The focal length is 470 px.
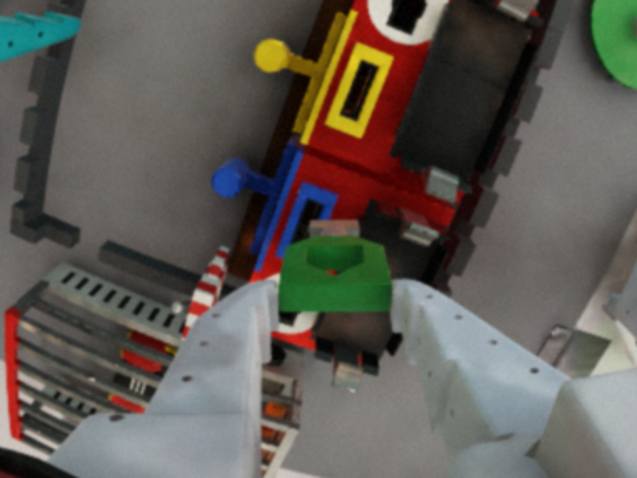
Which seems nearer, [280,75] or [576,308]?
[280,75]

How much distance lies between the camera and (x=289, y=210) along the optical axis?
16.3cm

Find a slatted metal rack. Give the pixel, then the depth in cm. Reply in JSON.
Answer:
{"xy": [84, 287], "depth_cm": 21.0}

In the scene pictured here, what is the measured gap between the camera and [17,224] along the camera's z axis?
0.639ft

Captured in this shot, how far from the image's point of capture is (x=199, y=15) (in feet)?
0.579

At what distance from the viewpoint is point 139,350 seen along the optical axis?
19.0cm

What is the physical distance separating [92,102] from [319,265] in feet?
0.476

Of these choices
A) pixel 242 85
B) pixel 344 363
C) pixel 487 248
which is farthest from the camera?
pixel 487 248

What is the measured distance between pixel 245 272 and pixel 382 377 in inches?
3.68

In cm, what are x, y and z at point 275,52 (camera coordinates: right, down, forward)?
(-1.5, -6.6, 15.5)

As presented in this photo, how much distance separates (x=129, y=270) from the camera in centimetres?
21.2

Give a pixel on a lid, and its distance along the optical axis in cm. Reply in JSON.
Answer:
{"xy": [636, 27], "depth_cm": 15.7}

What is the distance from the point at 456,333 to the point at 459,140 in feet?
0.314

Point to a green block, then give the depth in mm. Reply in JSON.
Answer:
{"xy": [367, 260], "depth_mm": 107}

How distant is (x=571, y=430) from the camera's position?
0.086 feet

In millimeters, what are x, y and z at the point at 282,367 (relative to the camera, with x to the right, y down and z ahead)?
(-17, 62, 218)

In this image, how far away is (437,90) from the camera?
0.477 ft

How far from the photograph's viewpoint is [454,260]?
194mm

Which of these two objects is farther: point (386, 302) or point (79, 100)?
point (79, 100)

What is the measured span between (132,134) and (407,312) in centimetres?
16.0
